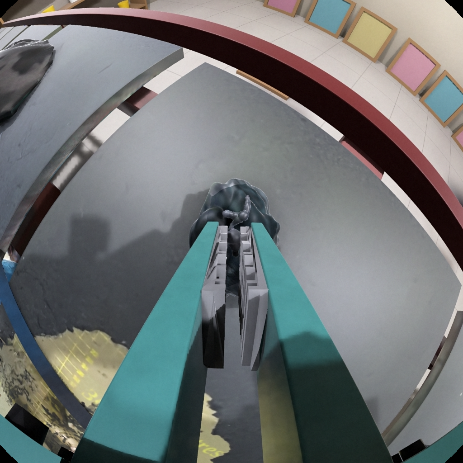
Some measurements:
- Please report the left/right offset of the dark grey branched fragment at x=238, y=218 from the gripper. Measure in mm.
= right: 2
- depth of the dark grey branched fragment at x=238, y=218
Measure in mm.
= 104
